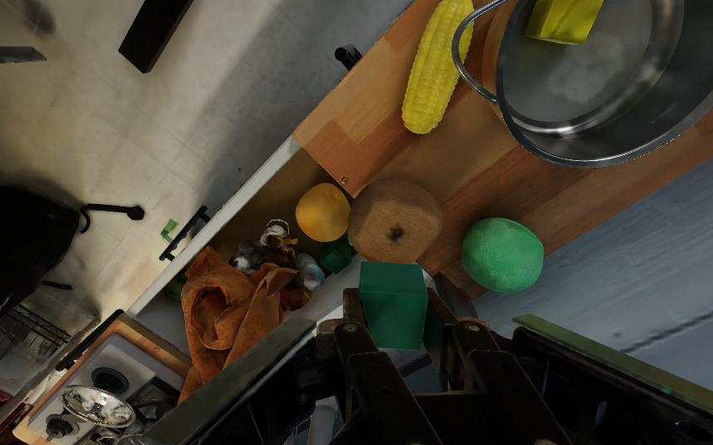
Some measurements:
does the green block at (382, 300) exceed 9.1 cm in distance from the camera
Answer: Yes.
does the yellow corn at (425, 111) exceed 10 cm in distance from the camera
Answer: Yes.
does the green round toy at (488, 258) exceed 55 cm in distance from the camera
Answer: No.
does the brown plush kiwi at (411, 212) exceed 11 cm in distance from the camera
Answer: Yes.
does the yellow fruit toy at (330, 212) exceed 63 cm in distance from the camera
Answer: No.
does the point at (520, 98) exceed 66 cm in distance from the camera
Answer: No.
